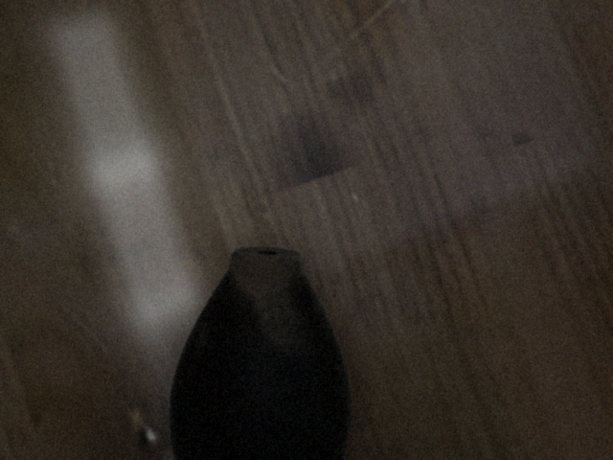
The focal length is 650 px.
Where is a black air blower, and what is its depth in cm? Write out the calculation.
Location: (273, 343)
Opposite edges: (181, 353), (341, 353)
Size in the image = 341 - 181 = 160 px
True size ≈ 4.5 cm
Distance from the camera = focal length * true size / size in the image = 650 * 4.5 / 160 = 18.3 cm
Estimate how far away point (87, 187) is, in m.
0.221
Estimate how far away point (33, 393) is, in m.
0.212
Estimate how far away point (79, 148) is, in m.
0.222
